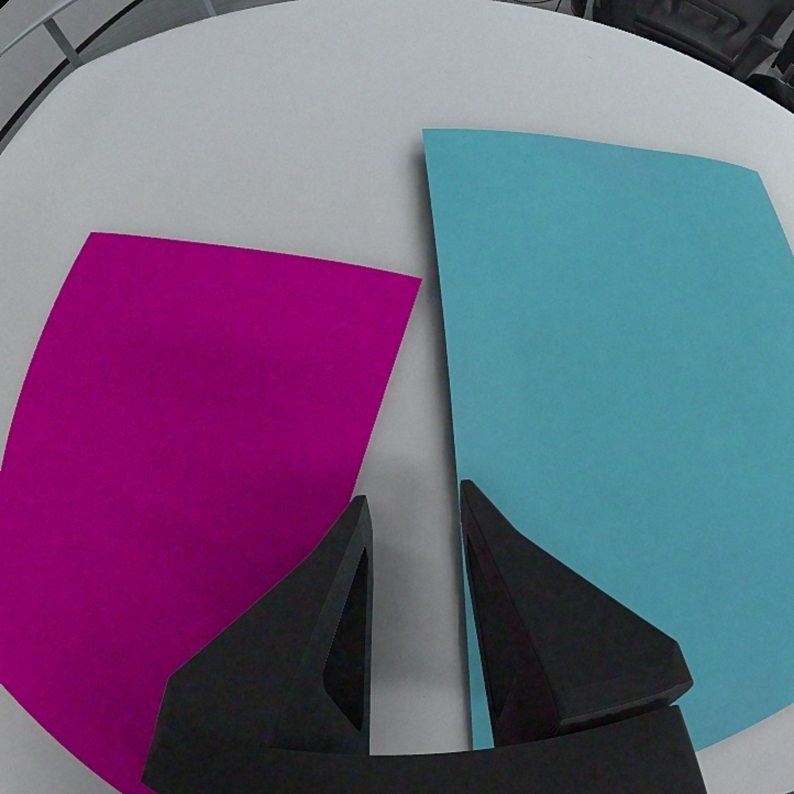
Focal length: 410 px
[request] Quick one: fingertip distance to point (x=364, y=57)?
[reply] 29 cm.
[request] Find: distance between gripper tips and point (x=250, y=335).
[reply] 10 cm.
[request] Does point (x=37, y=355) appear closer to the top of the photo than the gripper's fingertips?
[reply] Yes.
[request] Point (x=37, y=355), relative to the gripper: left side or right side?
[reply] Left.
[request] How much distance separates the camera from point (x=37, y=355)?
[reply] 16 cm.
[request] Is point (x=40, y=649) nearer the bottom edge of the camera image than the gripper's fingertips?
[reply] Yes.
